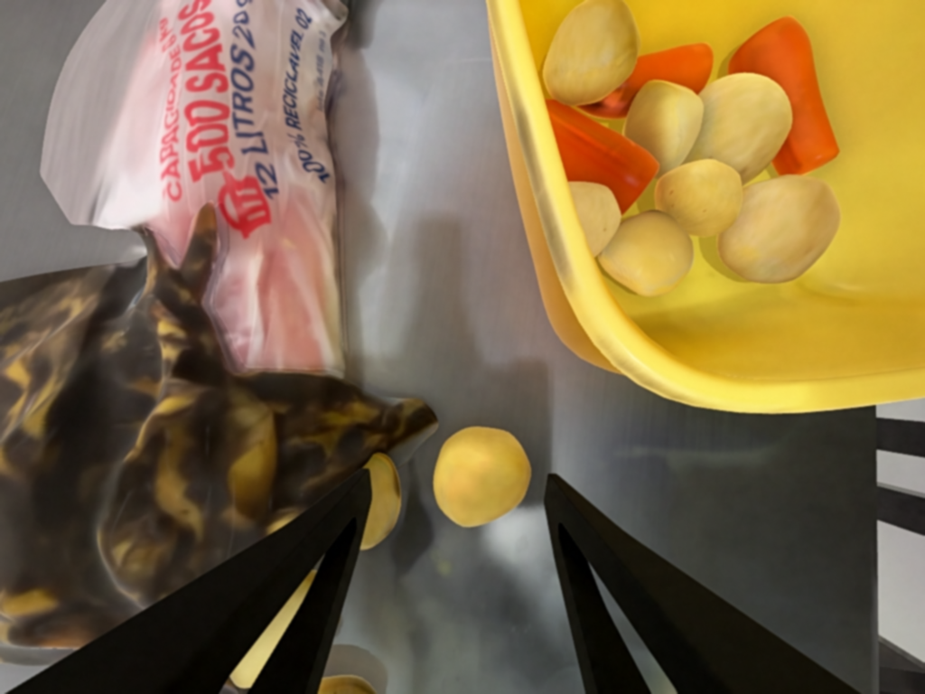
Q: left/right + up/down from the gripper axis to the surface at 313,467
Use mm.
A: 66 millimeters left; 13 millimeters down
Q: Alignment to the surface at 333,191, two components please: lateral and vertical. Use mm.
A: 71 millimeters left; 110 millimeters up
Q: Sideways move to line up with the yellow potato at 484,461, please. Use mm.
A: 11 millimeters right
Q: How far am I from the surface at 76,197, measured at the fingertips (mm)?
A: Around 237 millimeters
